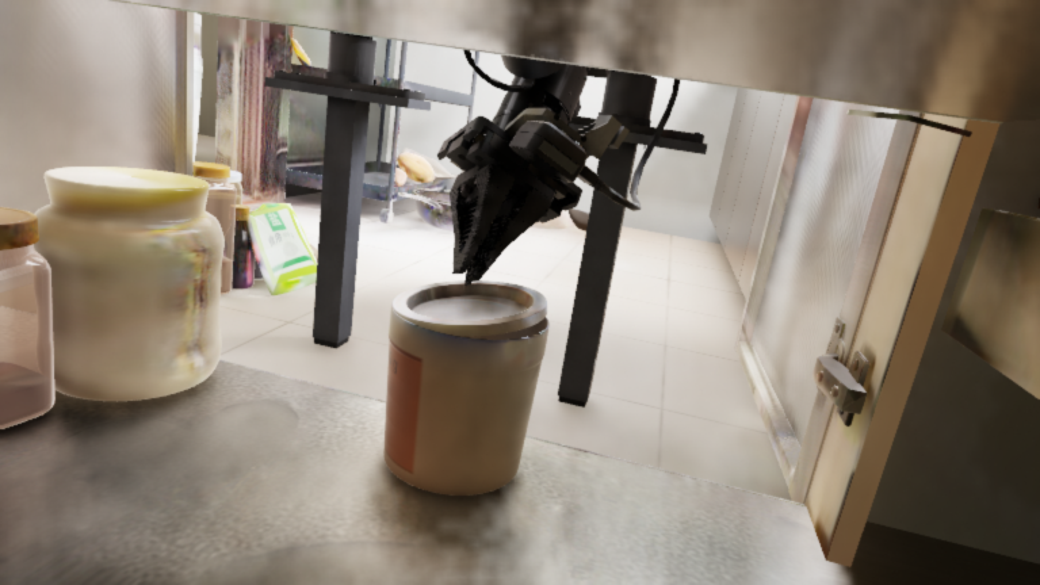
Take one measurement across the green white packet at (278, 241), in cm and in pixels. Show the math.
True span: about 17.0 cm
Edge pixels: (264, 204), (297, 289)
Apparent span = sqrt((297 - 264)^2 + (289 - 204)^2) = 91 px
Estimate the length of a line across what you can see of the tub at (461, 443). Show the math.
True span: about 10.0 cm
Edge pixels: (386, 399), (532, 408)
Apparent span = sqrt((532 - 386)^2 + (408 - 399)^2) = 146 px
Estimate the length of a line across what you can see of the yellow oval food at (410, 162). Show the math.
True span: about 14.1 cm
Edge pixels: (401, 153), (429, 181)
Apparent span = sqrt((429 - 401)^2 + (181 - 153)^2) = 40 px
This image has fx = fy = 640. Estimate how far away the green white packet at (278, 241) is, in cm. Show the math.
Distance = focal length * true span / apparent span = 640 * 17.0 / 91 = 119.6 cm
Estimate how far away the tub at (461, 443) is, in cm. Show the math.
Distance = focal length * true span / apparent span = 640 * 10.0 / 146 = 43.8 cm
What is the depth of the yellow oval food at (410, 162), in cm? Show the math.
Distance = focal length * true span / apparent span = 640 * 14.1 / 40 = 225.6 cm
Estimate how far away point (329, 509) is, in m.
0.40
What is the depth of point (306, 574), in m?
0.34
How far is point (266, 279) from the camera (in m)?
1.14
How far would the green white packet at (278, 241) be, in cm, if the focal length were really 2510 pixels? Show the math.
Distance = focal length * true span / apparent span = 2510 * 17.0 / 91 = 468.9 cm
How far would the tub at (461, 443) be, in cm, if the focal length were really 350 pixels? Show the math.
Distance = focal length * true span / apparent span = 350 * 10.0 / 146 = 24.0 cm
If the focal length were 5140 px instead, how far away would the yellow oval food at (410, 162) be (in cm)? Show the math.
Distance = focal length * true span / apparent span = 5140 * 14.1 / 40 = 1811.8 cm
